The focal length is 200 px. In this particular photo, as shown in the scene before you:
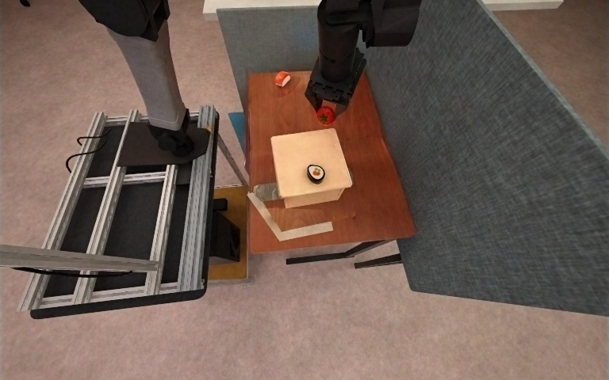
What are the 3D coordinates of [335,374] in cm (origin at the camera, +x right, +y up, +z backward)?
(14.3, -84.5, -91.7)

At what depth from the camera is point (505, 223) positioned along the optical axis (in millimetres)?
283

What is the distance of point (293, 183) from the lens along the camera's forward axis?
1.368 ft

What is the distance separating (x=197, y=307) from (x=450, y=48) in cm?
133.0

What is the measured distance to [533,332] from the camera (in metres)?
0.997

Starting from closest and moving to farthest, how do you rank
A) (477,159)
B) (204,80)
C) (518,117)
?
1. (518,117)
2. (477,159)
3. (204,80)

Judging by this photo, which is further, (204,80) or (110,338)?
(204,80)

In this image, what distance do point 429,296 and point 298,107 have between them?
1.144m

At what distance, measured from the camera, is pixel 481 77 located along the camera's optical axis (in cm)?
29.8

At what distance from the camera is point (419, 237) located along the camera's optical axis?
1.593 feet

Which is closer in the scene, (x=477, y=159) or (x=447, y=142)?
(x=477, y=159)

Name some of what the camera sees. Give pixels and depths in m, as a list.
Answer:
- beige drawer box (296, 158): 0.441 m

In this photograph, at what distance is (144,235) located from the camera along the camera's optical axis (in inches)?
19.25

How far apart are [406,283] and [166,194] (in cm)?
116.9

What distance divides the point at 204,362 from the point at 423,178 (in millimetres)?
1197

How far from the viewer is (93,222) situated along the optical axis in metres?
0.498

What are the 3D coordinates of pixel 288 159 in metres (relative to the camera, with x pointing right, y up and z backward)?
(-0.036, 0.067, -0.440)

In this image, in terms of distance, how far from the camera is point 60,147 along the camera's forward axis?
1.366 meters
